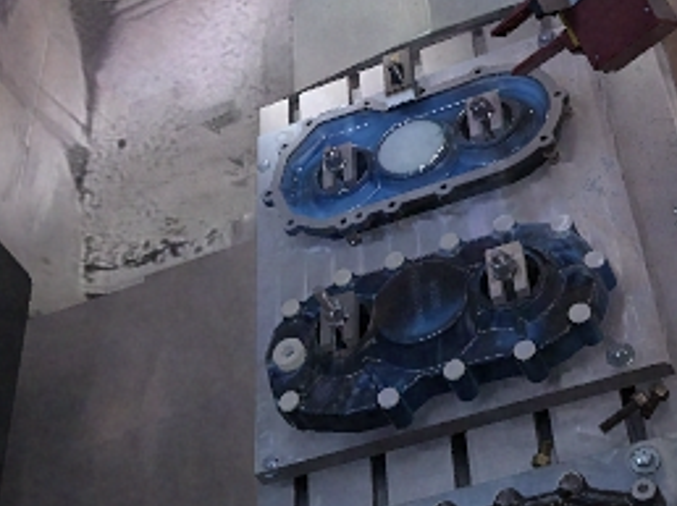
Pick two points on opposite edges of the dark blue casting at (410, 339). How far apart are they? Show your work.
True size ≈ 43.0 cm
Opposite edges: (270, 385), (613, 275)
Apparent size = sqrt((613 - 270)^2 + (385 - 275)^2) = 360 px
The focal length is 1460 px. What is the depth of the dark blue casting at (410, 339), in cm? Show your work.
Depth = focal length * true size / apparent size = 1460 * 43.0 / 360 = 174.4 cm
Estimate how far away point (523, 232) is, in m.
1.752
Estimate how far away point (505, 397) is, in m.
1.654
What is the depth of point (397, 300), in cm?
173.1
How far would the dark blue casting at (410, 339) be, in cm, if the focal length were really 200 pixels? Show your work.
Depth = focal length * true size / apparent size = 200 * 43.0 / 360 = 23.9 cm
